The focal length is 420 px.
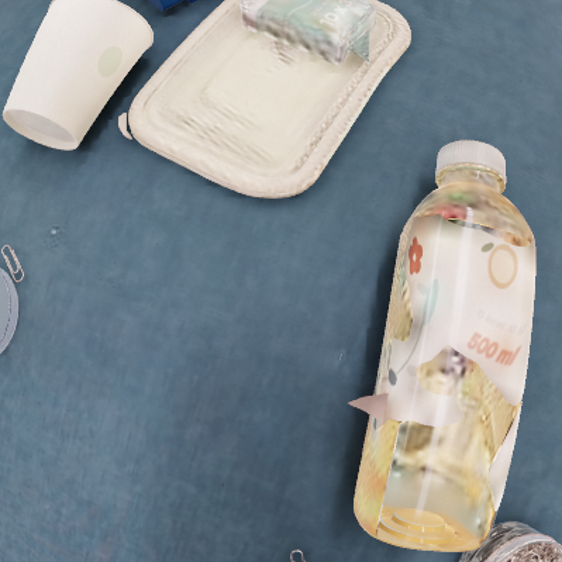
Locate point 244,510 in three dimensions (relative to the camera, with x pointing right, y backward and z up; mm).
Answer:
(-19, -192, -115)

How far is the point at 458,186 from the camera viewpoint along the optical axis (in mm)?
174

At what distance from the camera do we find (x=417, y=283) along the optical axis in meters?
0.16

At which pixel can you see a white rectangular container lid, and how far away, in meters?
(245, 109), 0.236 meters

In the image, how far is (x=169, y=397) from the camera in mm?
205

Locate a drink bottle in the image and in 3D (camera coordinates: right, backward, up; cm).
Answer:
(479, 279), at (7.7, -15.3, 0.2)

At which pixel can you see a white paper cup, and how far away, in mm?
(92,58), 200 mm

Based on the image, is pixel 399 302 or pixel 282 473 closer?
pixel 399 302

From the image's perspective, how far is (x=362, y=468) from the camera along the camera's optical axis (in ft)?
0.56

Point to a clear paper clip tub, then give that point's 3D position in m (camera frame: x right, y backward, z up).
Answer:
[497, 545], at (0.110, -0.163, -0.129)

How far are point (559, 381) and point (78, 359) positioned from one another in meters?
0.27

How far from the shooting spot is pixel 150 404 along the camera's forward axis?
20.4cm

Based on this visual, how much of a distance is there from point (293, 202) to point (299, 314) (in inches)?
2.40

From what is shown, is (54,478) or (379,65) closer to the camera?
(54,478)

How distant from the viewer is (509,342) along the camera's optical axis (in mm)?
148

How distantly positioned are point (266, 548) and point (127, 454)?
0.290 ft

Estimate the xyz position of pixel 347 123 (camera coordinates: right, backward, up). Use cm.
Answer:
(3.7, -23.0, 9.1)

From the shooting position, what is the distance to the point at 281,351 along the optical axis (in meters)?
0.21

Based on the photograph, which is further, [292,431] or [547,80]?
[547,80]

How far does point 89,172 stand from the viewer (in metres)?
0.23

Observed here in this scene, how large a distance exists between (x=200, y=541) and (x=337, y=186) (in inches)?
8.01

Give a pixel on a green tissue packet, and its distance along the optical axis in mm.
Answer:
[347,26], 227 mm
